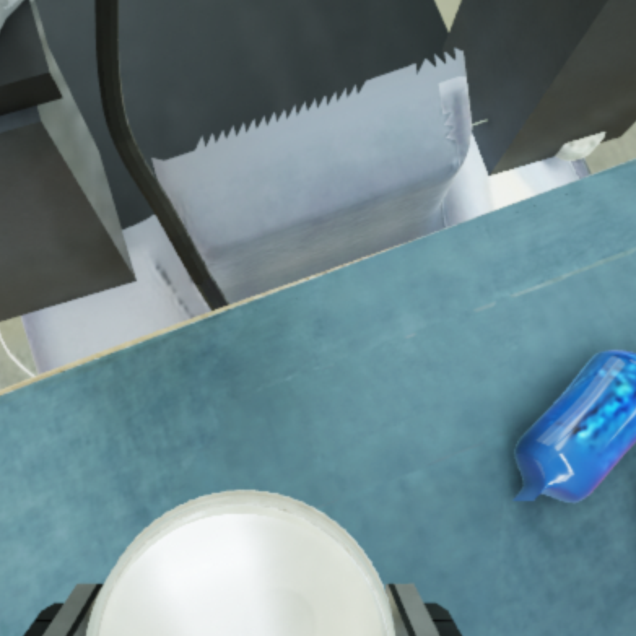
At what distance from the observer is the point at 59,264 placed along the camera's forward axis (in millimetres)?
644

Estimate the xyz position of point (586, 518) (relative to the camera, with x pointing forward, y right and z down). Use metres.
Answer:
(0.403, 0.136, 0.102)

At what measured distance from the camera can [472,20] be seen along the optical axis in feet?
2.404

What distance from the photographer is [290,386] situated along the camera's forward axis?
0.409m

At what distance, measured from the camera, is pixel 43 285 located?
678mm

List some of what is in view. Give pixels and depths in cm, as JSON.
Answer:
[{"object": "blue snack packet", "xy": [625, 396], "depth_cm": 37.5}]

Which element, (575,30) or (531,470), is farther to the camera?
(575,30)

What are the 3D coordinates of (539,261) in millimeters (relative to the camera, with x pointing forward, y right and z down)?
(433, 118, -30)

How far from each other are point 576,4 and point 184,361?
1.232 ft

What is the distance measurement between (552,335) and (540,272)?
0.115 ft

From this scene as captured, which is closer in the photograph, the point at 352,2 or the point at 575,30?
the point at 575,30

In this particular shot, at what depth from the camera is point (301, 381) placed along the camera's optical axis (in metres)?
0.410

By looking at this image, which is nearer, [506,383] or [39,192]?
[506,383]

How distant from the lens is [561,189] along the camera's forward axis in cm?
44.3

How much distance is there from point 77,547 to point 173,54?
2.707 feet

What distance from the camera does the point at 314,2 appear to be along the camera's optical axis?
1090 millimetres

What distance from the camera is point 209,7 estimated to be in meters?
1.079

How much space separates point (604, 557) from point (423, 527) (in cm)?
9.2
